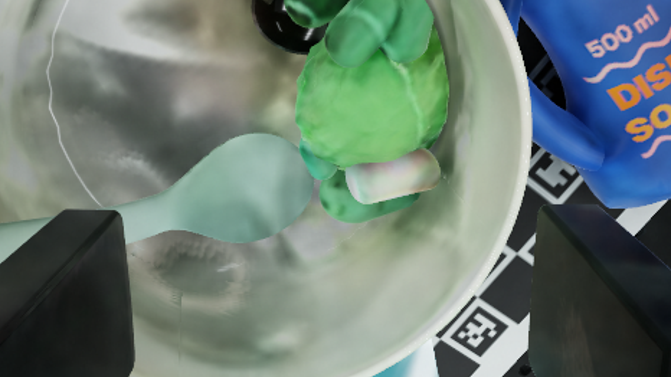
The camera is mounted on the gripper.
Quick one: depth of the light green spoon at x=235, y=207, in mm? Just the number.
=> 211
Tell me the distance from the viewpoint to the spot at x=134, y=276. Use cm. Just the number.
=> 20.9
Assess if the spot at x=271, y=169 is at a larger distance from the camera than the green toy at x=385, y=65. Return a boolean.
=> True
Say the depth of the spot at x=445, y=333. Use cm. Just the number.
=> 25.2
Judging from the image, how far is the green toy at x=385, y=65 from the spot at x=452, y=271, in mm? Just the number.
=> 54
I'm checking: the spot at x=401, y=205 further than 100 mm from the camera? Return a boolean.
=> True
